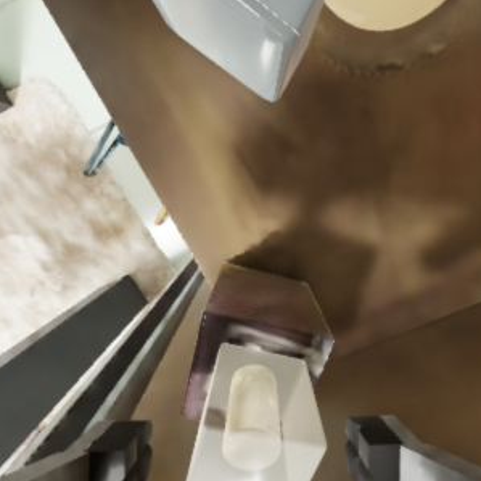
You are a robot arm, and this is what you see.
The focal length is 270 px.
so is the point at [124, 356] left of the tool tip or what
Return a boolean.
true
Is the point at [108, 411] located at the right of the gripper, in this picture? Return a boolean.
false
left/right + up/down from the tool axis to the square bottle at [269, 303]
0.8 cm to the right / 4.0 cm up
After a 8 cm push forward along its pointing axis, is the end effector still shy of the point at [108, 411]? Return a boolean.
true
How much do the fingers need to go left or right to get in line with the point at [267, 325]?
0.6 cm to the right
What advance is still needed to bring the fingertips level with the square bottle at [269, 303]?
3.2 cm
Hand frame: the point at [267, 325]'s up/down offset from the tool axis?
3.3 cm up
